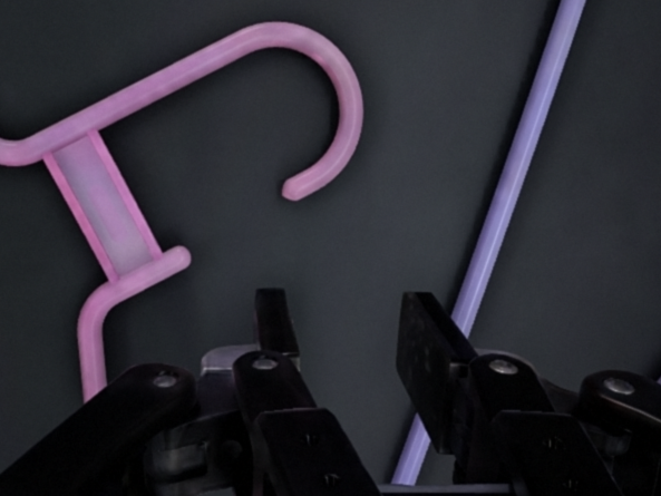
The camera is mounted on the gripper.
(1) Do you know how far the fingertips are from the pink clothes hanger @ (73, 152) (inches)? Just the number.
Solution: 4
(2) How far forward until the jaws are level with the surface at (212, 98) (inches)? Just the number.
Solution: 2
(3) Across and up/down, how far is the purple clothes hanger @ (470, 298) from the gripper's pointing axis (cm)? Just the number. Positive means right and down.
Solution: (+5, +1)
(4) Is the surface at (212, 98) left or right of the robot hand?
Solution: left
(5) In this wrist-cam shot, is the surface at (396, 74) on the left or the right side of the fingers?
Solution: right
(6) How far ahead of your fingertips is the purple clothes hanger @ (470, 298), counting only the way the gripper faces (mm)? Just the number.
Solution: 42
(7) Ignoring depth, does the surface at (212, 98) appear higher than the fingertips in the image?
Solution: yes
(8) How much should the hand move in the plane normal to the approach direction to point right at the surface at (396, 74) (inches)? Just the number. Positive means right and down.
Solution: (+1, -2)
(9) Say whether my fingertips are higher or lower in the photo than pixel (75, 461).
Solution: higher
